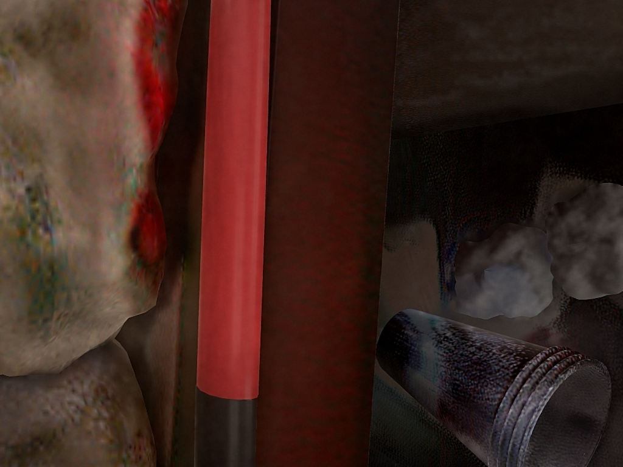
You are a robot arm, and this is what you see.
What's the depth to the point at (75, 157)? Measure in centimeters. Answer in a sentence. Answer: In this image, the depth of the point at (75, 157) is roughly 8.3 centimetres.
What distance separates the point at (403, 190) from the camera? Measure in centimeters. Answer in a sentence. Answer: The estimated depth of the point at (403, 190) from the camera is 47.1 centimetres.
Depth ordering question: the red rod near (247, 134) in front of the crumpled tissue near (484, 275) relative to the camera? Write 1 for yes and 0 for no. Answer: 1
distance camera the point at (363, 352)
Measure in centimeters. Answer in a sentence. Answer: The camera depth at the point at (363, 352) is 9.4 centimetres.
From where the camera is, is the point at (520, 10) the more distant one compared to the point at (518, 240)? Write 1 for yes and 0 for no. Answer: 0
